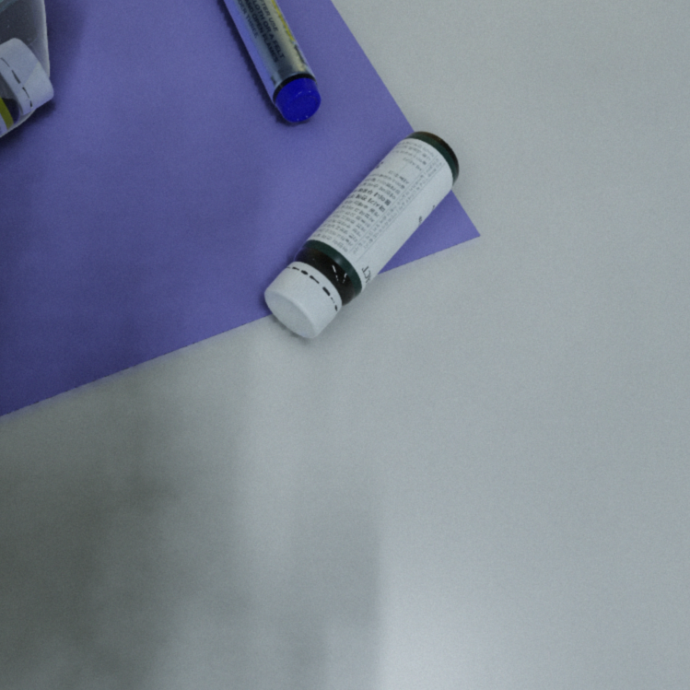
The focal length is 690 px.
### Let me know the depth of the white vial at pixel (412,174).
That's 223 millimeters.

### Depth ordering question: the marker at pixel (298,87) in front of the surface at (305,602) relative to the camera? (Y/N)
N

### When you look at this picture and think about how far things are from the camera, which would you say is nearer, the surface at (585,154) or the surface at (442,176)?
That's the surface at (442,176).

